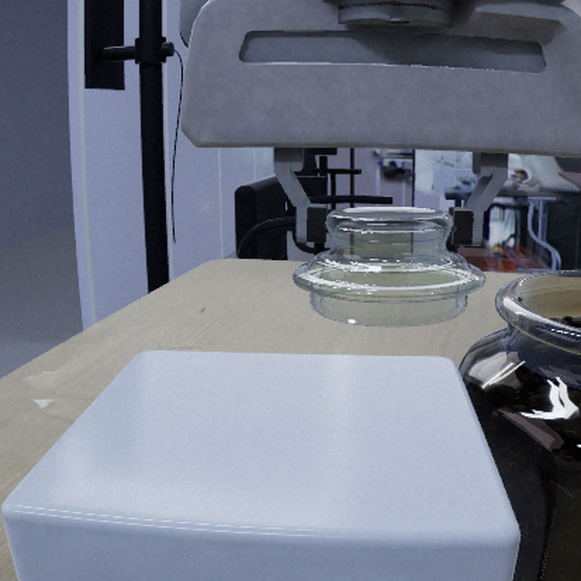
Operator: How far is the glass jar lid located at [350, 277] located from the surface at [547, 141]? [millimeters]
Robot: ~114 mm
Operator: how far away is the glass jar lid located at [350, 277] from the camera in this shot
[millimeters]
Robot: 307 mm, roughly.
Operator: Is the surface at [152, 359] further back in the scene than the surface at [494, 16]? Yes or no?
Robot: no
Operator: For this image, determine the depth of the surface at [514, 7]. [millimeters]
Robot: It's roughly 281 mm from the lens.
